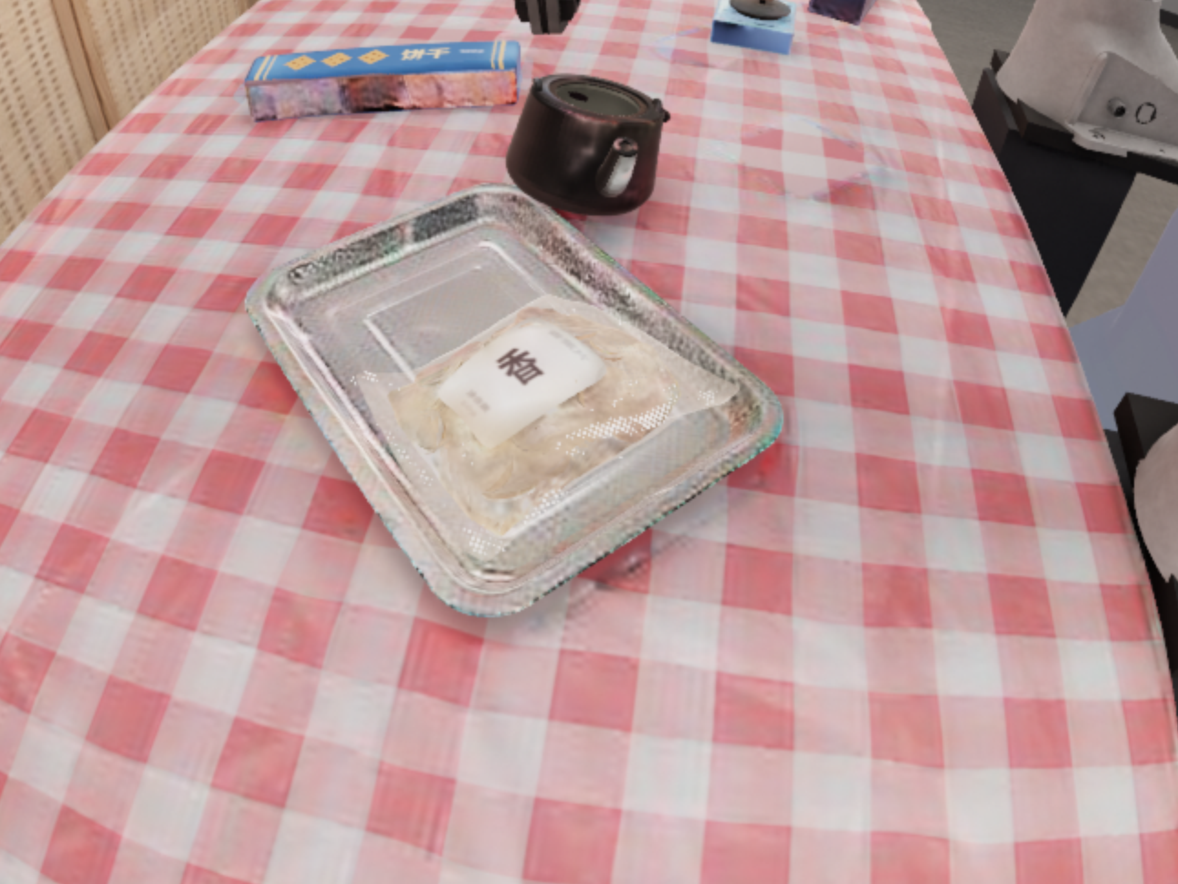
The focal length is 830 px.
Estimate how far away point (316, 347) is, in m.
0.415
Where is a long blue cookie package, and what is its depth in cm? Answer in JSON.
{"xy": [362, 86], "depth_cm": 57.2}
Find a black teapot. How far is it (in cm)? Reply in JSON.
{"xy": [594, 121], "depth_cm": 44.8}
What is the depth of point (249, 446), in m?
0.369
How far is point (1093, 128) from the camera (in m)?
0.639
